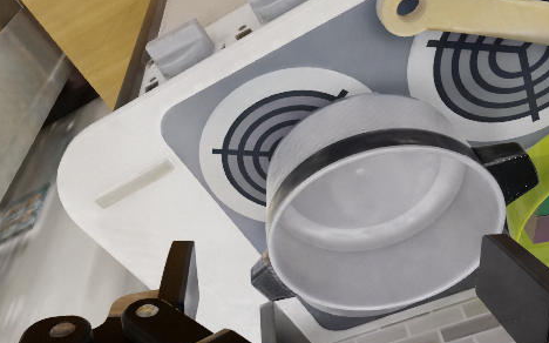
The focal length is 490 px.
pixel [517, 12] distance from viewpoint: 10 inches
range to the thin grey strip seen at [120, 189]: 12 inches
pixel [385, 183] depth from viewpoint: 13 inches
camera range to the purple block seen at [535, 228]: 13 inches
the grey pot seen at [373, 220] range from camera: 13 inches
